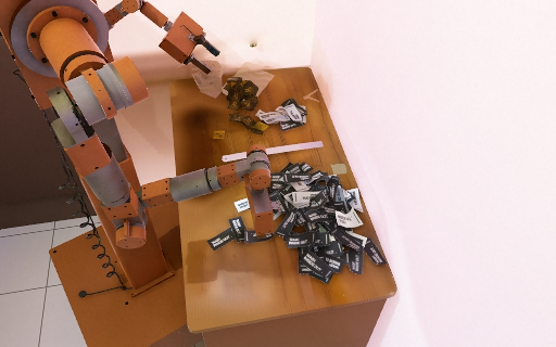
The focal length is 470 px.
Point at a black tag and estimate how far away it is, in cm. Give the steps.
Pixel: (224, 240)
Edge pixels: (210, 246), (233, 232)
Size in the image = sqrt((233 - 210)^2 + (246 - 232)^2) = 27 px
Real size ≈ 7.5 cm
Distance = focal length * real size / size in the image = 470 * 7.5 / 27 = 130.6 cm
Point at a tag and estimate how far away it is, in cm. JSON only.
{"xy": [297, 197], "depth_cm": 137.0}
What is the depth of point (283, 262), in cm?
126.9
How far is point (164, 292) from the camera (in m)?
1.712
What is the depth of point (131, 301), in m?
1.686
